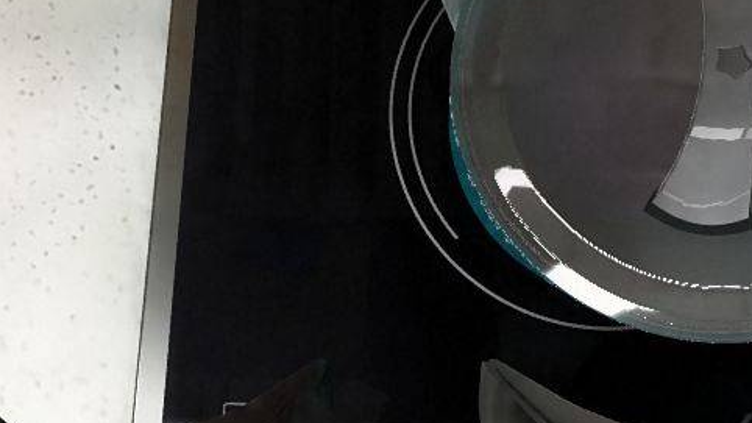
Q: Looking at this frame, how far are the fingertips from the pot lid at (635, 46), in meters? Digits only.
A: 0.084
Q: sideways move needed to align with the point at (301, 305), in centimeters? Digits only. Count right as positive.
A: -3.3
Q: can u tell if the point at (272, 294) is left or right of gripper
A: left
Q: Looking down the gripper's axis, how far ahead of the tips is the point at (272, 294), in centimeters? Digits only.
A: 8.7
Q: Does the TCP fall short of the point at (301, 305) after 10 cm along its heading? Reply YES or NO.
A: NO.
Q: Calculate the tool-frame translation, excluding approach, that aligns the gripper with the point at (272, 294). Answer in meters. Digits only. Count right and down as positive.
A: -0.043, 0.068
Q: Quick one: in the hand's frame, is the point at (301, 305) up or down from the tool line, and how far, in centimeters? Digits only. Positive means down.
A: 7.1
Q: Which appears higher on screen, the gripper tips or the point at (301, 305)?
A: The point at (301, 305).
